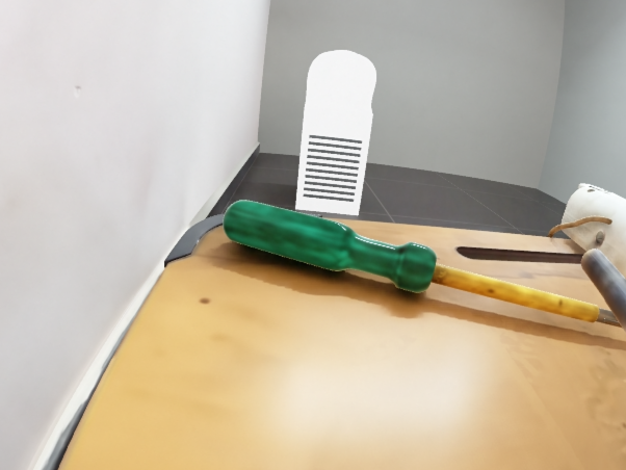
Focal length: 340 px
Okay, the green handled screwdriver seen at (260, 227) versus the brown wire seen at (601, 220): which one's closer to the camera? The green handled screwdriver.
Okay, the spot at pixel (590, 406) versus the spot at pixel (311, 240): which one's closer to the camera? The spot at pixel (590, 406).
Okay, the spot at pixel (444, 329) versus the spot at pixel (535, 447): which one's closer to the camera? The spot at pixel (535, 447).
